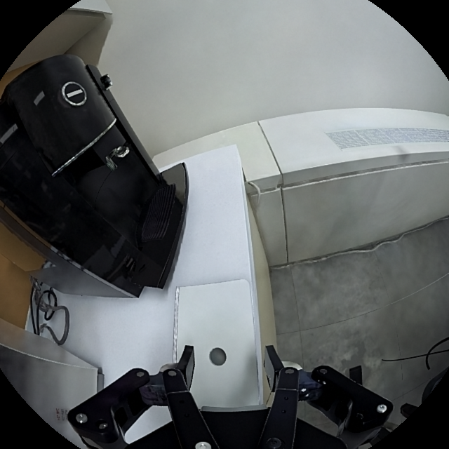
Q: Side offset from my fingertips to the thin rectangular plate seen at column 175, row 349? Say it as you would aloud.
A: left sixty-two millimetres
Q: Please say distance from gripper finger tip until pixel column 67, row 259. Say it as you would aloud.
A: two hundred millimetres
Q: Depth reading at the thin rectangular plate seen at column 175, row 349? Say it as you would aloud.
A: one hundred seventy-three millimetres
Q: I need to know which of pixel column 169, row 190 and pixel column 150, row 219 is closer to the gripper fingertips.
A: pixel column 150, row 219
